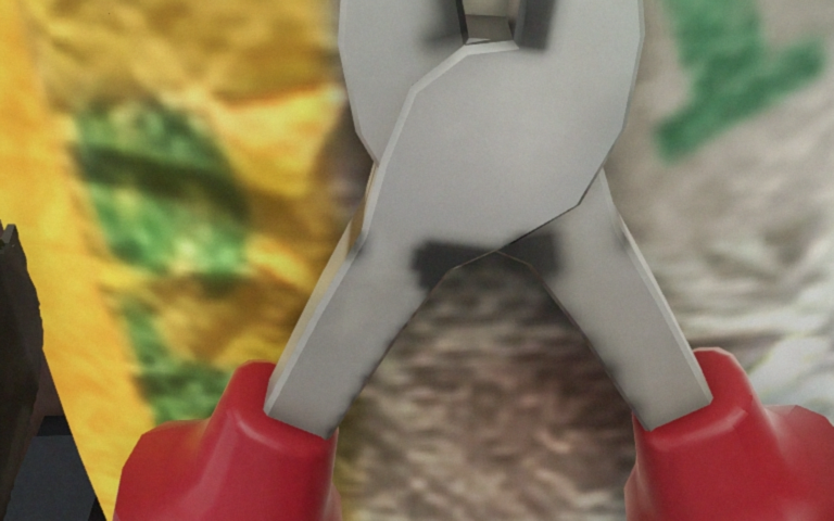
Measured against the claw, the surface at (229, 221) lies left.
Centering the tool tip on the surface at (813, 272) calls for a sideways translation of 0.039 metres to the right.
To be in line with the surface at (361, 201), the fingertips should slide 0.013 metres to the left.
